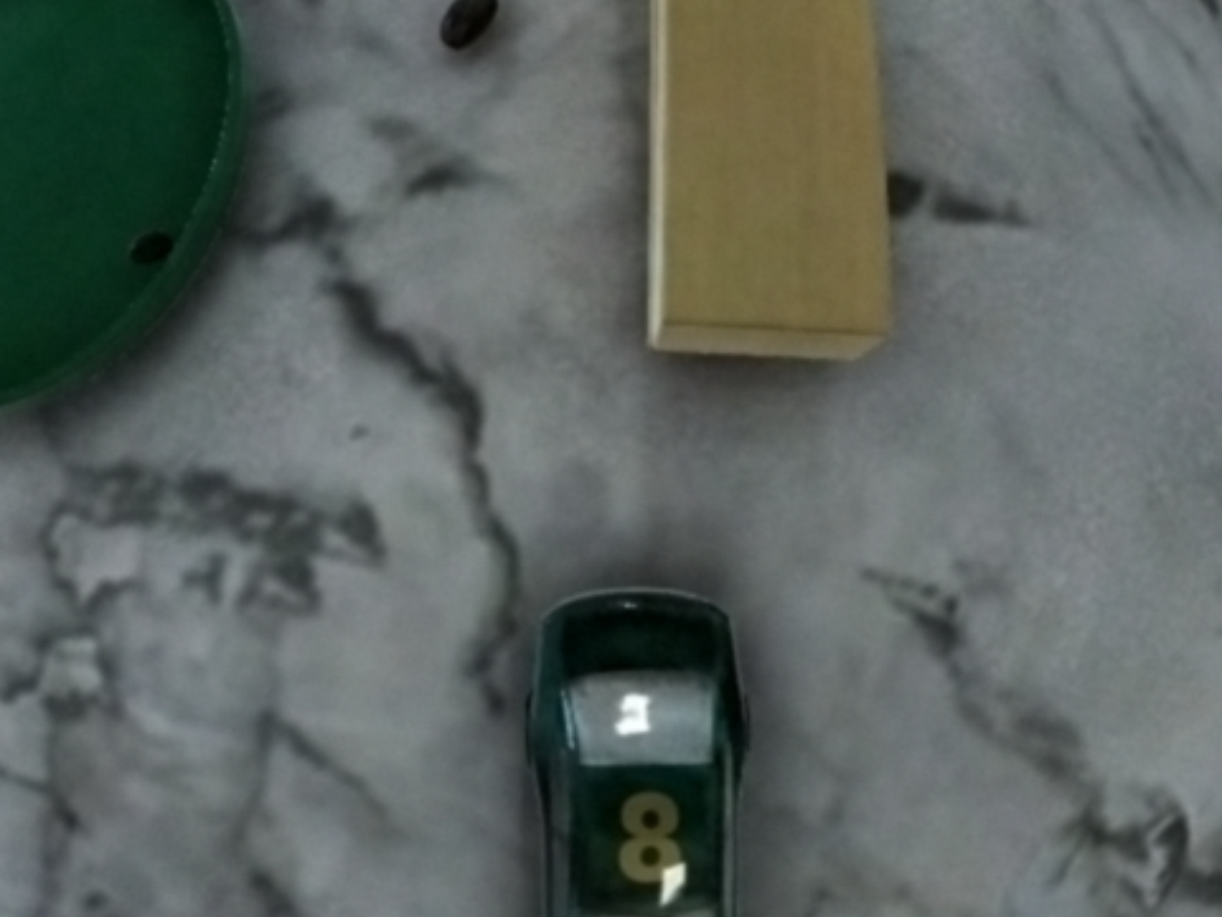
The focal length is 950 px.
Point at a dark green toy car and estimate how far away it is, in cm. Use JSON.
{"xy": [618, 750], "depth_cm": 10.6}
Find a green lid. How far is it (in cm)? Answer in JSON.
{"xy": [47, 64], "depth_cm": 12.7}
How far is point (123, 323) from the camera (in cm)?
11.8
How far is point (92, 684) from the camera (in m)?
0.12
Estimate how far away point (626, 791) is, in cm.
10.5
